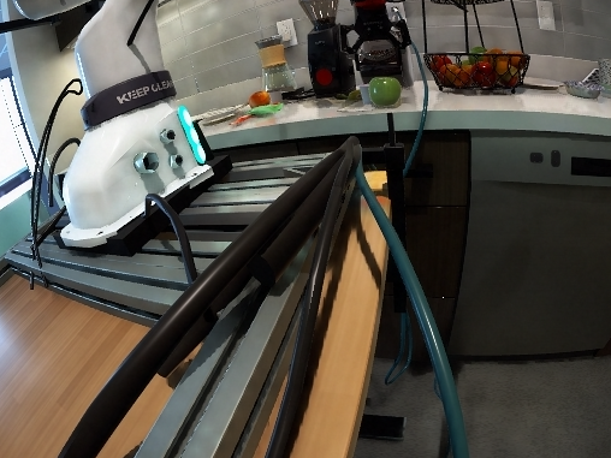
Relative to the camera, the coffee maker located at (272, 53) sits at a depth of 96.6 centimeters.
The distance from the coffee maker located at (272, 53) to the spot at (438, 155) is 74.0 centimeters.
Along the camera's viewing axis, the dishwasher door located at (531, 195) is 51.6 centimeters out.
